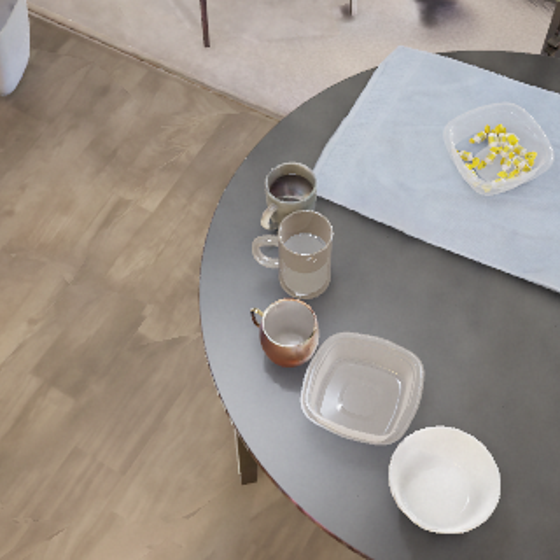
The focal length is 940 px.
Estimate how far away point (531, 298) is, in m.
1.591
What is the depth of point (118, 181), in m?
2.732
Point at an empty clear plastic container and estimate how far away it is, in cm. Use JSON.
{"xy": [382, 398], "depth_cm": 152.5}
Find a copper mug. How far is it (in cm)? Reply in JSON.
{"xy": [287, 342], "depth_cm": 158.8}
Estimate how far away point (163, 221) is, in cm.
264.6
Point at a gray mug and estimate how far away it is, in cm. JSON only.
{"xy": [289, 182], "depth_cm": 165.8}
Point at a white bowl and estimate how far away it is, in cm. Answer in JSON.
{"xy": [443, 499], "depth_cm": 142.9}
